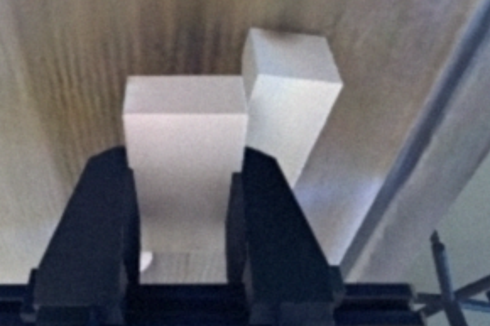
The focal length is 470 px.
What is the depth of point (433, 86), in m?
0.196
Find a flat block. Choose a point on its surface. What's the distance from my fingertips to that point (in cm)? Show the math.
Where the fingertips would meet: at (185, 173), depth ≈ 13.4 cm
Flat block: at (186, 142), depth ≈ 11.2 cm
Forward = object depth - fingertip depth = 11.2 - 13.4 = -2.2 cm
Right of the fingertips ≈ 0.0 cm
Down from the fingertips ≈ -0.9 cm
Total distance = √(forward² + right² + down²) = √((-2.2)² + 0.0² + (-0.9)²) = 2.4 cm
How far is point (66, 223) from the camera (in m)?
0.105
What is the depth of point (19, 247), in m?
0.286
